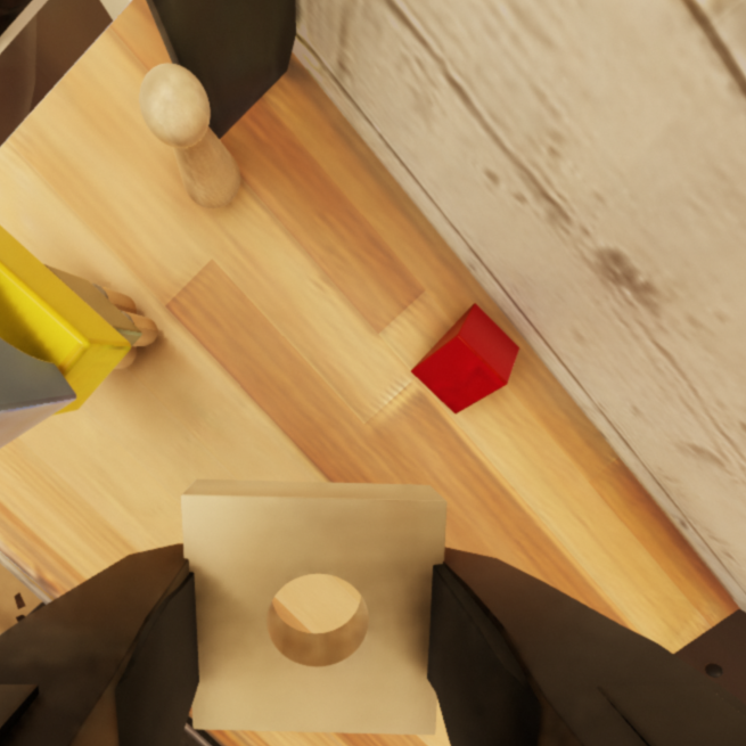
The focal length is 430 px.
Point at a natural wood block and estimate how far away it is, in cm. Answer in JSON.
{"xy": [313, 537], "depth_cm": 6.9}
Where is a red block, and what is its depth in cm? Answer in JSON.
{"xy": [464, 353], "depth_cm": 17.5}
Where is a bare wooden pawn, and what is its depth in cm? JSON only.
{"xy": [163, 109], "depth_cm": 12.1}
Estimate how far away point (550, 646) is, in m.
0.045
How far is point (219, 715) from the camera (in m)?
0.074
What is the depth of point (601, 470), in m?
0.202
